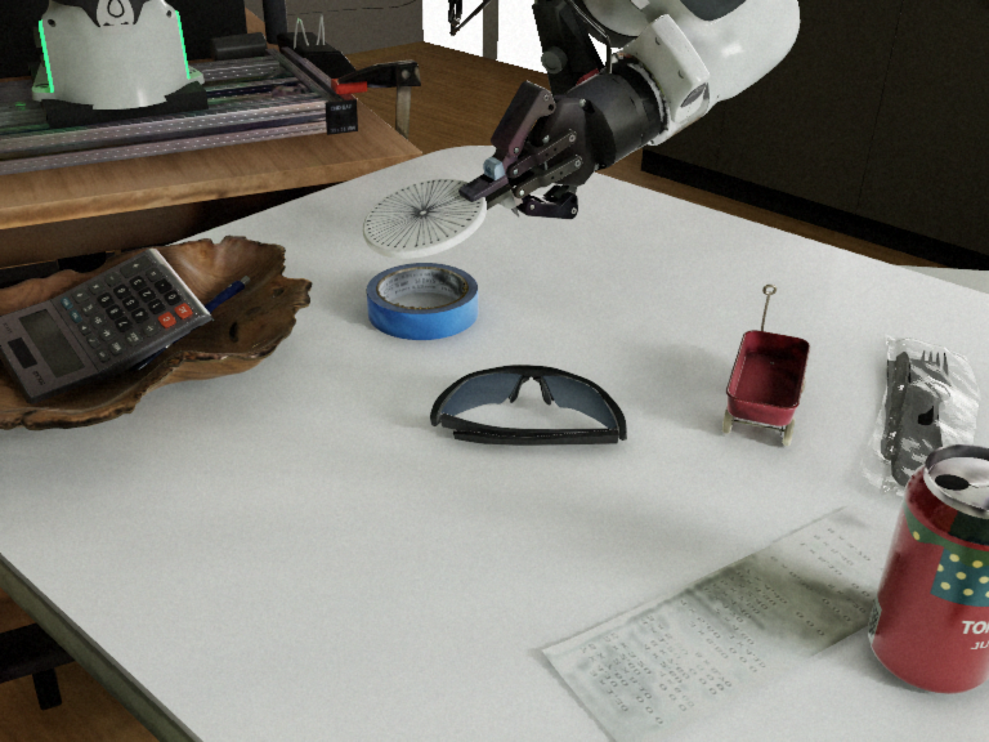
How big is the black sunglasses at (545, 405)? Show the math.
Physical span ~ 13.0 cm
Edges: (432, 405), (617, 405)
Span in the image = 617 - 432 = 185 px
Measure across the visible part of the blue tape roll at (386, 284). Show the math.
Physical span ~ 9.2 cm
Edges: (367, 301), (477, 301)
Span in the image = 477 - 367 = 110 px
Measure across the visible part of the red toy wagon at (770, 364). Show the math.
Physical span ~ 4.9 cm
Edges: (736, 356), (804, 373)
Span in the image = sqrt((804 - 736)**2 + (373 - 356)**2) = 70 px
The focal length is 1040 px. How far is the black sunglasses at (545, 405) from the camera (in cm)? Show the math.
Depth = focal length * physical span / span in the image = 1040 * 13.0 / 185 = 73.1 cm
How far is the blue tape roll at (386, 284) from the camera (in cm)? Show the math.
Depth = focal length * physical span / span in the image = 1040 * 9.2 / 110 = 87.0 cm
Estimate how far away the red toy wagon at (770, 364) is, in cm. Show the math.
Depth = focal length * physical span / span in the image = 1040 * 4.9 / 70 = 72.8 cm
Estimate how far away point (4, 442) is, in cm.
73.3
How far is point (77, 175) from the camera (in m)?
1.130
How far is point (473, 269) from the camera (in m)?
0.972
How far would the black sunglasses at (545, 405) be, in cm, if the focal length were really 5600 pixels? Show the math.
Depth = focal length * physical span / span in the image = 5600 * 13.0 / 185 = 393.5 cm
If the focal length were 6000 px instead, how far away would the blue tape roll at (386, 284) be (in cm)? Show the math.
Depth = focal length * physical span / span in the image = 6000 * 9.2 / 110 = 501.8 cm
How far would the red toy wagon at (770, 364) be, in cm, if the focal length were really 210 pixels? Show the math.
Depth = focal length * physical span / span in the image = 210 * 4.9 / 70 = 14.7 cm
